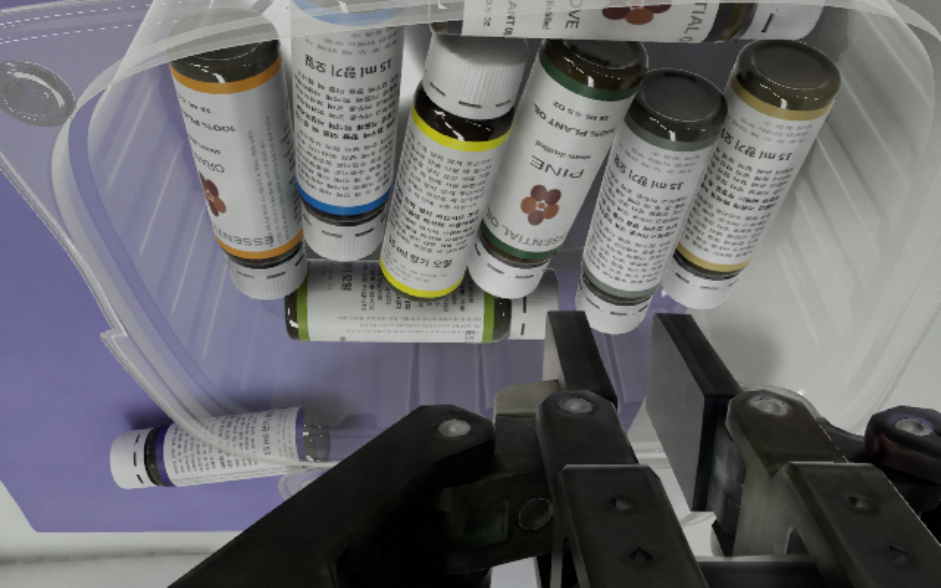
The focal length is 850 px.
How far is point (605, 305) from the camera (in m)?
0.242
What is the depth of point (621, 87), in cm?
18.2
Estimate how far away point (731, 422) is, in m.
0.125
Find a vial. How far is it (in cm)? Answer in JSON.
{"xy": [474, 90], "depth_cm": 18.1}
